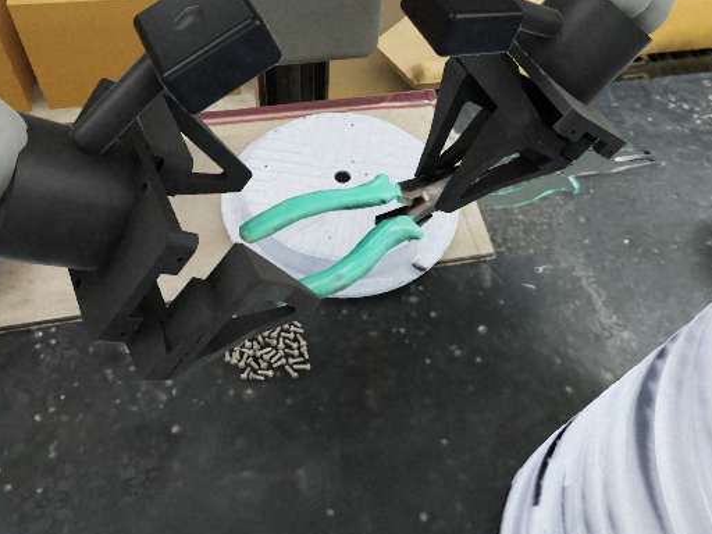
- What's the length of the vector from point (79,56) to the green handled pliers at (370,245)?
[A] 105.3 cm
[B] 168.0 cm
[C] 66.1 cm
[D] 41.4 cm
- B
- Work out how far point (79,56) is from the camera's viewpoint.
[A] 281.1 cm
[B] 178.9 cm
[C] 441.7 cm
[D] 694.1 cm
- B
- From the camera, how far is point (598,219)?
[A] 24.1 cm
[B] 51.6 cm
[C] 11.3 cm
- B
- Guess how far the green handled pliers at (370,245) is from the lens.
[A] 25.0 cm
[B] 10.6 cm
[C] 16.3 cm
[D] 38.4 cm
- D
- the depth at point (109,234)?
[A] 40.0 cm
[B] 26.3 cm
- B
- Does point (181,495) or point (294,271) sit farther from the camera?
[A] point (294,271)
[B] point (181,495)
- A
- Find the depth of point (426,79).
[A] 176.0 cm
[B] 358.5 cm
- A
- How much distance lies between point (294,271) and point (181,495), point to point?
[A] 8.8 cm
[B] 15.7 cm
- B
